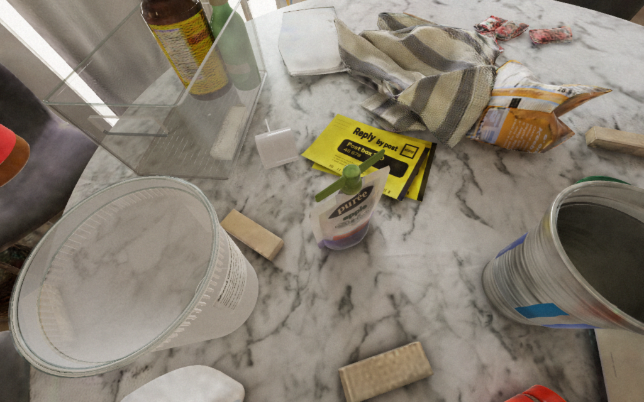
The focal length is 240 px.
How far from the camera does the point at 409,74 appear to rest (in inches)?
14.57

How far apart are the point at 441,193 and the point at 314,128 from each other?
0.204 meters

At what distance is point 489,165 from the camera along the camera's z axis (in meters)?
0.324

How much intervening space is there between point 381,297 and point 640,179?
36.0 centimetres

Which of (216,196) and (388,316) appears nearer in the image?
(388,316)

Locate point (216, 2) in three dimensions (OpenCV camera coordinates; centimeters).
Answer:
(-13.9, -26.3, 32.2)

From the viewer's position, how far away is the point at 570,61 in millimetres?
420

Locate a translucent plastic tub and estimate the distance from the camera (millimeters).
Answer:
(125, 282), 201 millimeters

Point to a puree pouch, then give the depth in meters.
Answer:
[351, 213], 0.217 meters

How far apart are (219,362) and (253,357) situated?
33 millimetres

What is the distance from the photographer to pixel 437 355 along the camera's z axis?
22.5cm

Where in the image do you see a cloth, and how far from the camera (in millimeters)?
(423, 57), 380 millimeters

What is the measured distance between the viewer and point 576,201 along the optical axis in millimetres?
180

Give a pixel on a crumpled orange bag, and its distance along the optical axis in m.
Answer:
(532, 127), 0.290 m

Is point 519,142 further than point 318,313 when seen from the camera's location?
Yes

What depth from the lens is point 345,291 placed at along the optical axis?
0.257 m

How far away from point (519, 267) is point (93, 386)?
1.280 ft

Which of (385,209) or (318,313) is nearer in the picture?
(318,313)

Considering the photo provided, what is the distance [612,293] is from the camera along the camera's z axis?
0.191 m

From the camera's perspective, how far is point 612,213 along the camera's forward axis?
177 millimetres

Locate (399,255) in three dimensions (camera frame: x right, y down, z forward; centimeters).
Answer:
(8.6, 6.1, 27.2)
